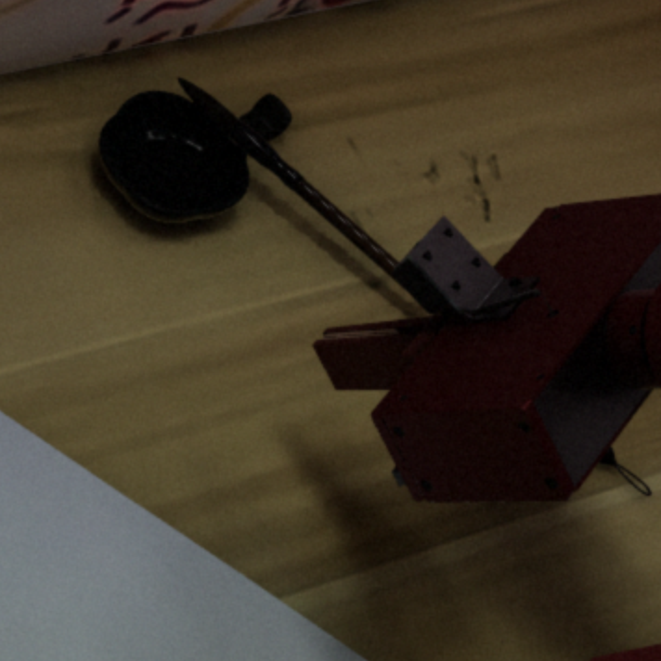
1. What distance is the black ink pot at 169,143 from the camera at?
About 120.6 centimeters
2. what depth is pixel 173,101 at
About 120.4 centimeters
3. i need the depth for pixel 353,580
About 110.8 centimeters
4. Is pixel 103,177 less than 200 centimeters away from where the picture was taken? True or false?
True
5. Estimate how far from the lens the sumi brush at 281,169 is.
About 118.9 centimeters
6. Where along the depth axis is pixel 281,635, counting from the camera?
About 107.7 centimeters
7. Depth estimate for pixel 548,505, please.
About 116.3 centimeters
